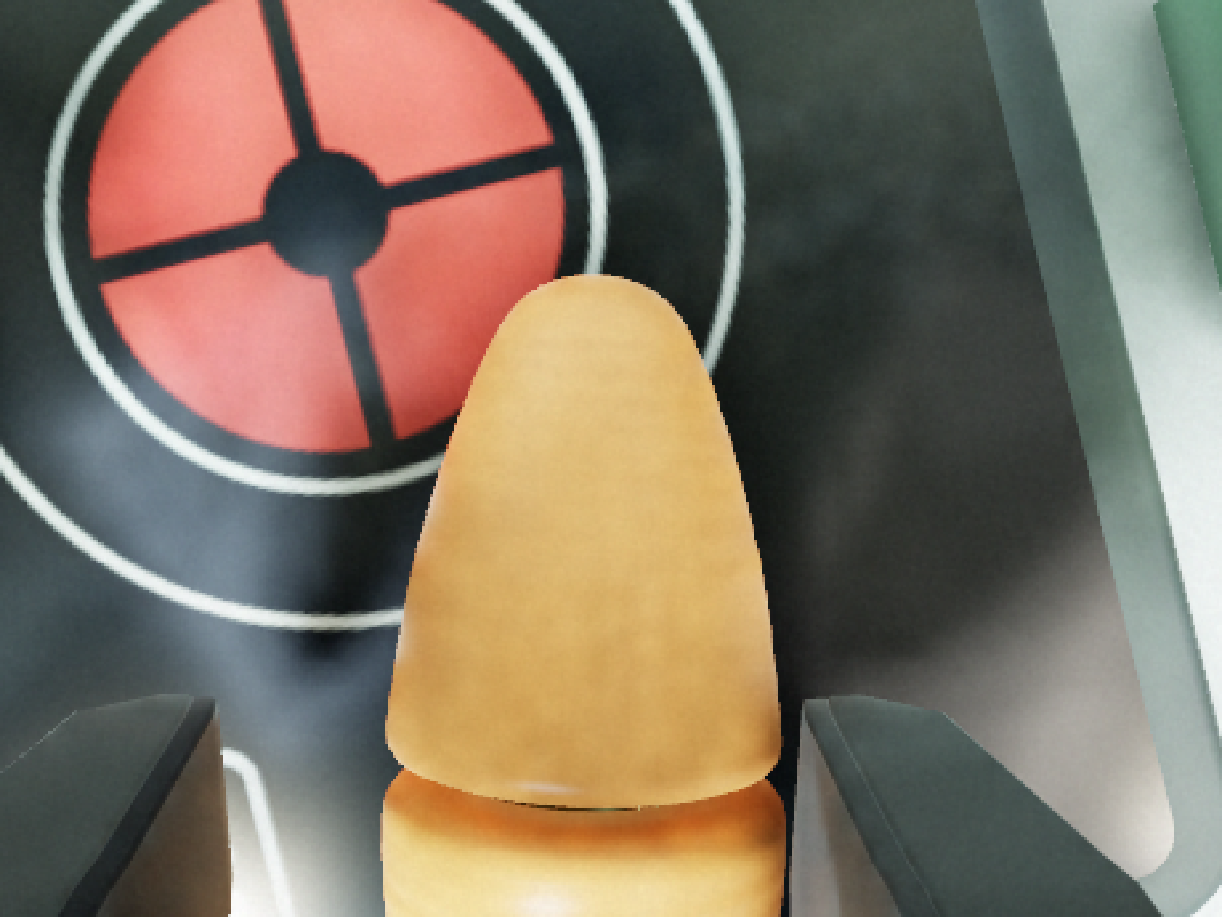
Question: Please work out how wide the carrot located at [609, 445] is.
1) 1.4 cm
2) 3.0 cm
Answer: 2) 3.0 cm

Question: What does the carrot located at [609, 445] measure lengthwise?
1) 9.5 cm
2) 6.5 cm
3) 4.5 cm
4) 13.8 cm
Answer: 3) 4.5 cm

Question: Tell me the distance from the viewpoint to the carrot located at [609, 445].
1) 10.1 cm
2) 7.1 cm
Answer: 1) 10.1 cm

